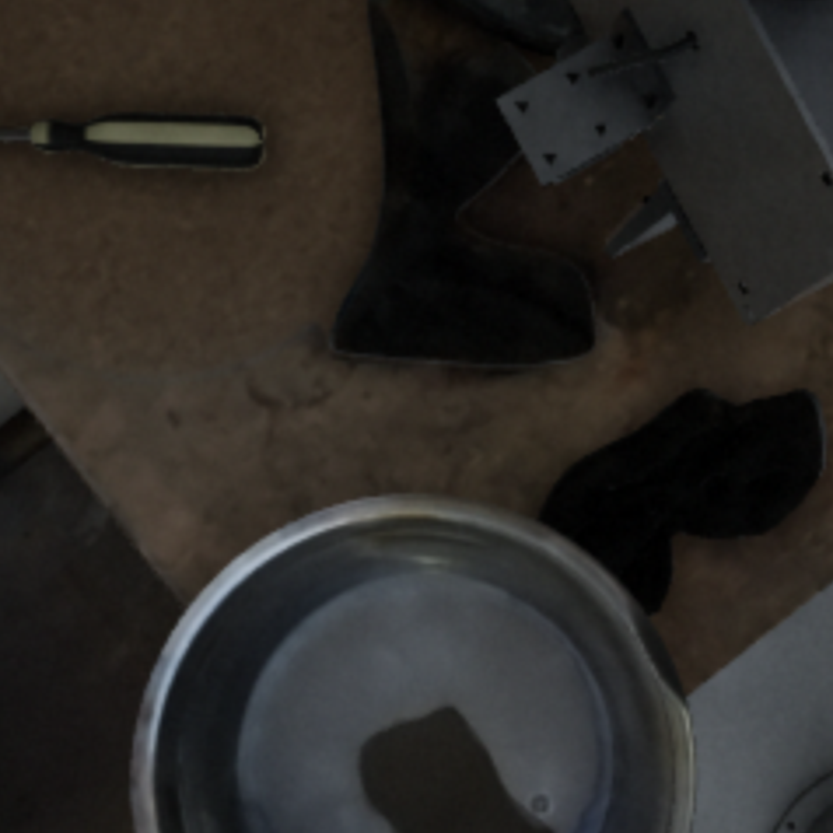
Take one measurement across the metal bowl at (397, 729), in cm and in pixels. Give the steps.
True span ≈ 18.9 cm
Opposite edges: (130, 778), (696, 778)
Span in the image = 696 - 130 = 566 px
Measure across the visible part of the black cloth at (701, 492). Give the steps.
True span ≈ 5.8 cm
Opposite edges: (649, 420), (735, 538)
Span in the image = √((735 - 649)² + (538 - 420)²) = 146 px
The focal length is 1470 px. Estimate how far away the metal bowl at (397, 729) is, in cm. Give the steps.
Distance from the camera = focal length × true span / span in the image = 1470 × 18.9 / 566 = 49.1 cm
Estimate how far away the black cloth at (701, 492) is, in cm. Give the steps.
Distance from the camera = focal length × true span / span in the image = 1470 × 5.8 / 146 = 58.4 cm
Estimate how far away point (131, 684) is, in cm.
132.0
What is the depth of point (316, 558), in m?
0.509
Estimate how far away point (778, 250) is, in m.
0.377
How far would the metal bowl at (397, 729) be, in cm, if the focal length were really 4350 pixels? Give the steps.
Distance from the camera = focal length × true span / span in the image = 4350 × 18.9 / 566 = 145.3 cm
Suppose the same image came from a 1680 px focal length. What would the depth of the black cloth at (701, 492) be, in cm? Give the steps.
Distance from the camera = focal length × true span / span in the image = 1680 × 5.8 / 146 = 66.7 cm
